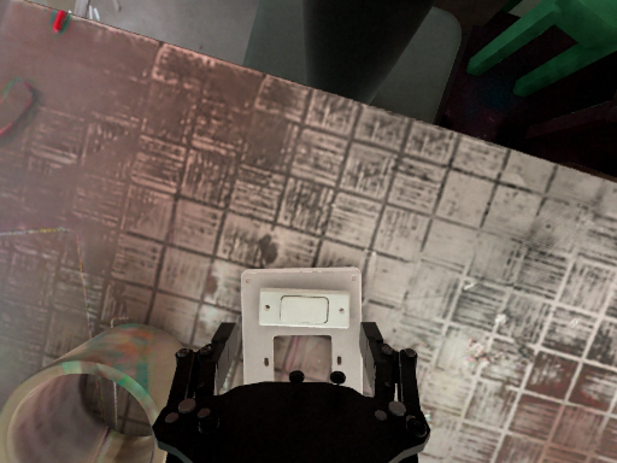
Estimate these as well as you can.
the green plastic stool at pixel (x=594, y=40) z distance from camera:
20.8 inches.
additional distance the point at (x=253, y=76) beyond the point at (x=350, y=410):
3.4 inches.
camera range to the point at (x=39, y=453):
6.9 inches.
